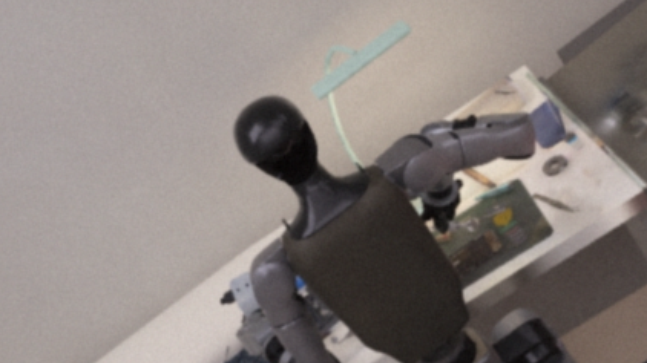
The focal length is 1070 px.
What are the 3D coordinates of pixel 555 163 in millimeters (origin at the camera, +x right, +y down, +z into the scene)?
(444, -35, 2034)

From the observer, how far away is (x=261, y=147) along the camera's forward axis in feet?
5.098

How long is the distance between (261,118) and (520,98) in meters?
0.837

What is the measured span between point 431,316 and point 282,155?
0.344m

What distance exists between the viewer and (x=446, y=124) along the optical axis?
180.0 centimetres

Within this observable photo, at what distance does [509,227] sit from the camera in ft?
6.473

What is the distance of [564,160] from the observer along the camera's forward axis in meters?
2.014

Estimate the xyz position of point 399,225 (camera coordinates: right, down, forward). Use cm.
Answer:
(11.5, 6.7, 161.8)

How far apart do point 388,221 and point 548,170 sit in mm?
529

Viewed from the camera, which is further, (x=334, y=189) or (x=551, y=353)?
(x=551, y=353)

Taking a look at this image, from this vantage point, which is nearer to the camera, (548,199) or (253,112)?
(253,112)

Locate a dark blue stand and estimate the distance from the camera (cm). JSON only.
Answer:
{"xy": [546, 132], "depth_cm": 212.1}

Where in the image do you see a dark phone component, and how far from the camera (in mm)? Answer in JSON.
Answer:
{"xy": [476, 251], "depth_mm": 1968}

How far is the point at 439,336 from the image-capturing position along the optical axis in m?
1.689

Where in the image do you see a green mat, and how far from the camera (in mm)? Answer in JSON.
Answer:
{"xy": [528, 228], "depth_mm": 1939}

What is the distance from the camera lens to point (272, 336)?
1804 mm

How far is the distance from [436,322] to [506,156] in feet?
0.949

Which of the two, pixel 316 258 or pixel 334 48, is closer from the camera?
pixel 316 258

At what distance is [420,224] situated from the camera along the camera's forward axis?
5.368 feet

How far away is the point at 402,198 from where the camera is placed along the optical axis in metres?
1.621
